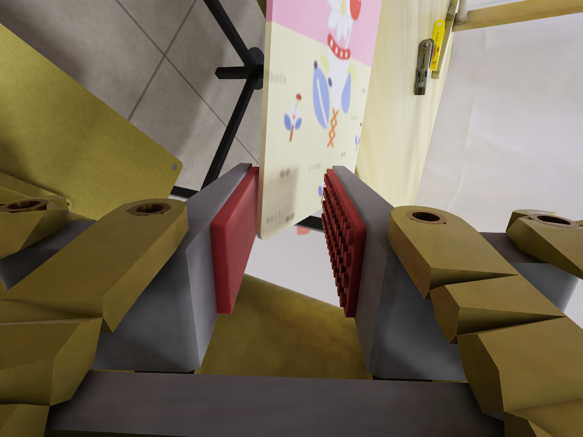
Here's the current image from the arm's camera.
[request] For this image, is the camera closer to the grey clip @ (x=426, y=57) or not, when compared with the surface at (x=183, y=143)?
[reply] yes
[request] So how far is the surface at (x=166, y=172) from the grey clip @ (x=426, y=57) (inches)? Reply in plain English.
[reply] The distance separating the surface at (x=166, y=172) and the grey clip @ (x=426, y=57) is roughly 19.5in.
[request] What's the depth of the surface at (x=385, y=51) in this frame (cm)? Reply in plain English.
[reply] The depth of the surface at (x=385, y=51) is 19.0cm.
